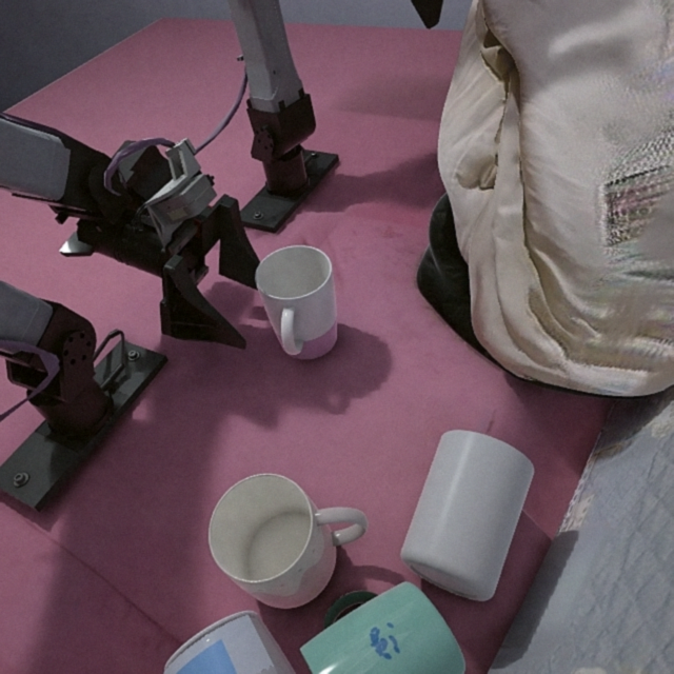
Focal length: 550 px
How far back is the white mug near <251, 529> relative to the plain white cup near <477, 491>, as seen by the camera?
69 mm.
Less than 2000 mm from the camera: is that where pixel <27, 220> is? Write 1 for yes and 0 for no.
1
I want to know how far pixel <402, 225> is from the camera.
772 mm.
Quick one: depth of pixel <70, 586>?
514 mm.
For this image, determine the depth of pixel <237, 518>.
465 mm.
